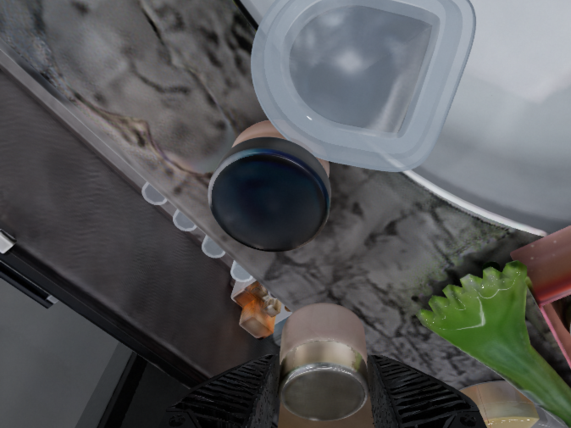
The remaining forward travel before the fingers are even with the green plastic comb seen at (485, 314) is 3.8 cm.
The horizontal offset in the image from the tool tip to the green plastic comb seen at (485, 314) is 7.9 cm right.
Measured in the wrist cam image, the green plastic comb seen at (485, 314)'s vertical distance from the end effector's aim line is 0.3 cm up.
